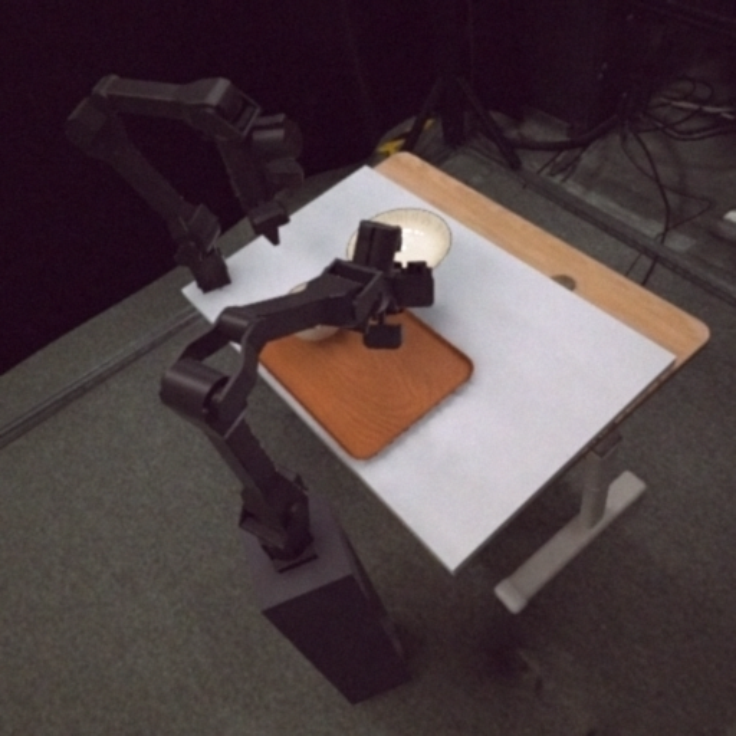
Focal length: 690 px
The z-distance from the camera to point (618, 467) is 1.7 meters.
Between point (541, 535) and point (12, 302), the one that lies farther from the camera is point (12, 302).
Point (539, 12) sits 2.3 meters from the camera.
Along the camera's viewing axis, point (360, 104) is 2.4 meters out.
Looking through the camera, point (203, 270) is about 1.3 meters away.
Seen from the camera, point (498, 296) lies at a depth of 1.2 meters.
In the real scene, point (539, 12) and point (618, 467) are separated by 1.5 meters, point to point.
